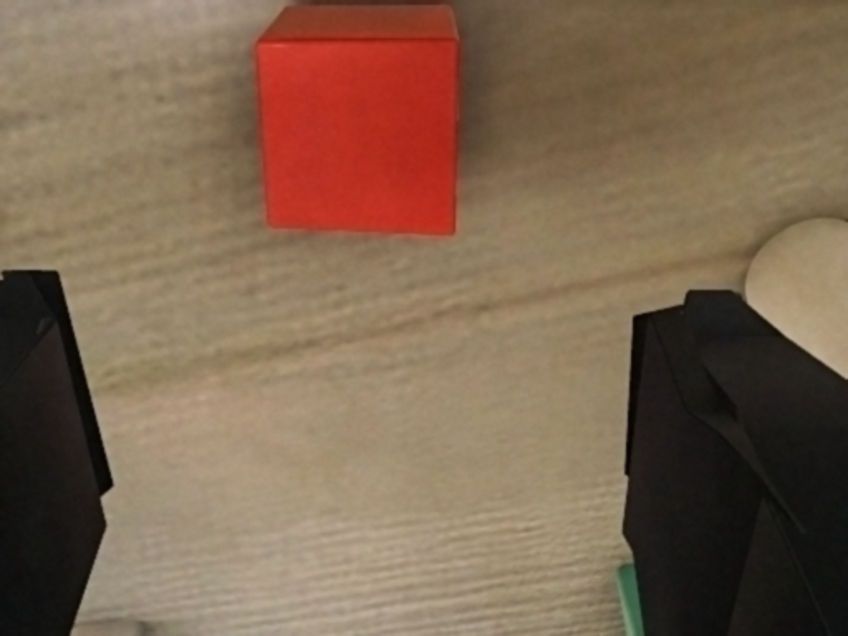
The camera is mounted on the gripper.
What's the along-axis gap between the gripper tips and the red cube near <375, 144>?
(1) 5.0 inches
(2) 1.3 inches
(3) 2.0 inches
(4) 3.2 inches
(3)
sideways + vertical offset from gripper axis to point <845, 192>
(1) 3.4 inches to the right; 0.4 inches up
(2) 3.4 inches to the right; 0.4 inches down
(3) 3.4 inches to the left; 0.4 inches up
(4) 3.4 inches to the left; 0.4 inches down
(2)
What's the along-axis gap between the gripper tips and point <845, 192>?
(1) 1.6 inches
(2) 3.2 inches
(2)
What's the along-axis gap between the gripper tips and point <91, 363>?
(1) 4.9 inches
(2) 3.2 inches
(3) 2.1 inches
(2)
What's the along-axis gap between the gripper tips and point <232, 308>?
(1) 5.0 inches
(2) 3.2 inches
(2)
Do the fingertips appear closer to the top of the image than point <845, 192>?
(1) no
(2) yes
(1)
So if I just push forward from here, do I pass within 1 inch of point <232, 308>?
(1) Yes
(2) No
(2)
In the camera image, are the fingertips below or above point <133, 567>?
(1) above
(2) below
(1)
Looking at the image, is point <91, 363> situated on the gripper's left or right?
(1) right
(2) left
(2)
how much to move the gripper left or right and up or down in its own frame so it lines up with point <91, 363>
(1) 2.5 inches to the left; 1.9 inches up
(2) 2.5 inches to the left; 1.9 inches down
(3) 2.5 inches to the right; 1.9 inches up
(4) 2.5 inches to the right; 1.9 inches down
(2)
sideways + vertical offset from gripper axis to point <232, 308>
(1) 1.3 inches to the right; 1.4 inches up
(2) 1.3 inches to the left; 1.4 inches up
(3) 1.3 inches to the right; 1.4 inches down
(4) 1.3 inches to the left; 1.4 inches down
(4)
